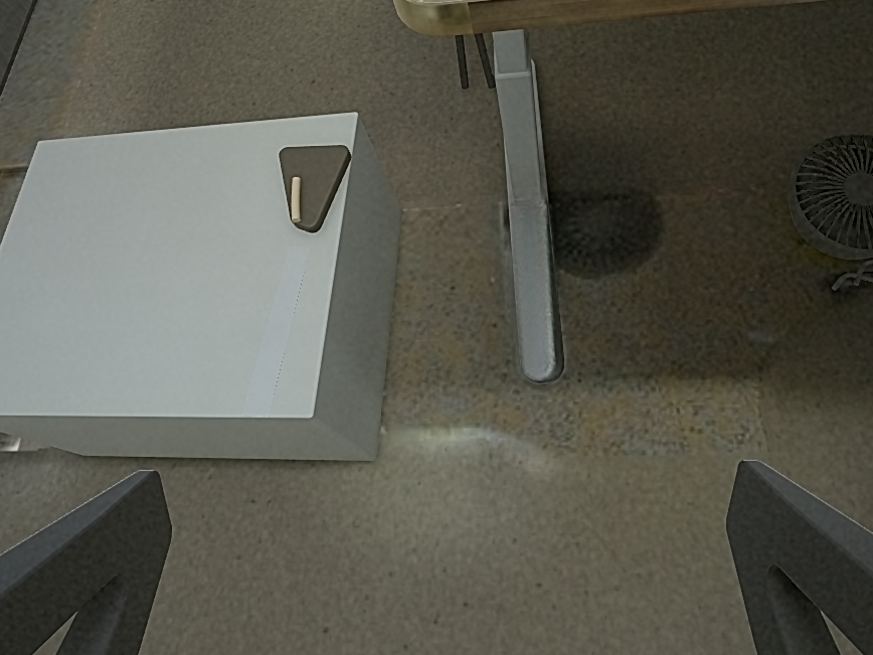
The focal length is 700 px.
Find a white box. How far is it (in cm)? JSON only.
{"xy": [138, 339], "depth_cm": 94.1}
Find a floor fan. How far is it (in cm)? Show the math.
Position in the image: (849, 188)
Edges: (849, 134), (869, 257)
Size in pixels = √((869 - 849)² + (257 - 134)²) = 125 px
Physical size ≈ 21.2 cm
Depth = focal length · physical size / size in pixels = 700 · 21.2 / 125 = 118.7 cm
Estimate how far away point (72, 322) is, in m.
0.968
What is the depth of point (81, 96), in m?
1.594
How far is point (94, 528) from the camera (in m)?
0.090
